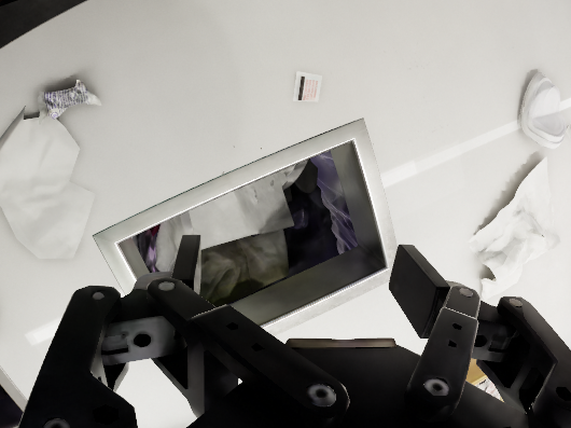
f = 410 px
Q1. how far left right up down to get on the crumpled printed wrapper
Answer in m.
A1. 0.162 m left and 0.057 m up, then it's aligned.

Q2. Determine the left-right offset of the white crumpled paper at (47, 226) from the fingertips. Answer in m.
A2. That's 0.196 m left.

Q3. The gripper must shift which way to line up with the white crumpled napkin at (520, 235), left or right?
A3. I'd say right.

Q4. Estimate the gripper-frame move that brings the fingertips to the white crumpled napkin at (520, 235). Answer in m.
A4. The fingertips will meet the white crumpled napkin at (520, 235) after a gripper-frame move of 0.344 m right, 0.092 m down and 0.237 m forward.

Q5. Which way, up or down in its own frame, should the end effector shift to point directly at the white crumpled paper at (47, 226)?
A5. To aim directly at the white crumpled paper at (47, 226), the end effector must shift, in its own frame, down.

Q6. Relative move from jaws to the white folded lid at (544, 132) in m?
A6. 0.361 m right, 0.042 m up and 0.251 m forward in the hand's frame.

